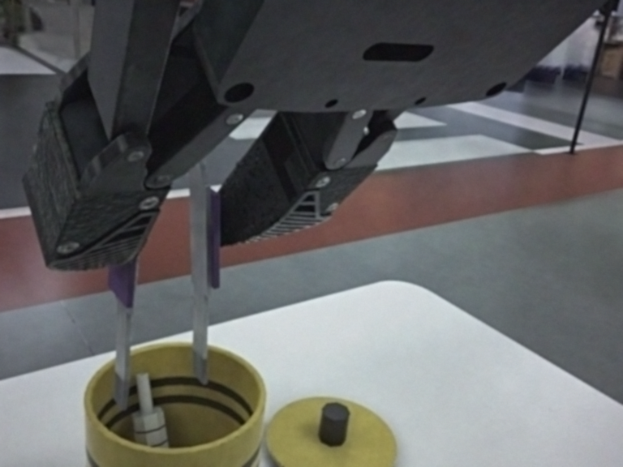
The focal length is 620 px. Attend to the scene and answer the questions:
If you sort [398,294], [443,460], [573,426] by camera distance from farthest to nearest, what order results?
[398,294] > [573,426] > [443,460]

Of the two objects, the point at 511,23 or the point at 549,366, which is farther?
the point at 549,366

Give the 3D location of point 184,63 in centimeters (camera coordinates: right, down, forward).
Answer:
(-2.5, -3.3, 12.2)

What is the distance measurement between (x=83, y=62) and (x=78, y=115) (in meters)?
0.013

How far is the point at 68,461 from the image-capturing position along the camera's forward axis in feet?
1.259

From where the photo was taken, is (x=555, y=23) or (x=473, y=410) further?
(x=473, y=410)

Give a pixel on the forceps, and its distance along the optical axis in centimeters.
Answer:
[202, 225], 22.4 centimeters

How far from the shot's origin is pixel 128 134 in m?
0.132

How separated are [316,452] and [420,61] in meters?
0.335

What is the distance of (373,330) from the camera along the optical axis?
0.571 meters

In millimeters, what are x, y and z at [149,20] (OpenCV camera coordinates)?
(-27, -36, 106)

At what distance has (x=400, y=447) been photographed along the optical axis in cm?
42.9

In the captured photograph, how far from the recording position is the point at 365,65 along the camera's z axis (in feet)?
0.365

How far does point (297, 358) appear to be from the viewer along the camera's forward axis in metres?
0.515

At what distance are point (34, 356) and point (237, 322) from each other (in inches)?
58.20

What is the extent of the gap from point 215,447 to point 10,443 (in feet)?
0.661

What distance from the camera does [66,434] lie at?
1.330ft

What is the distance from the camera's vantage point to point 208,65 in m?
0.101
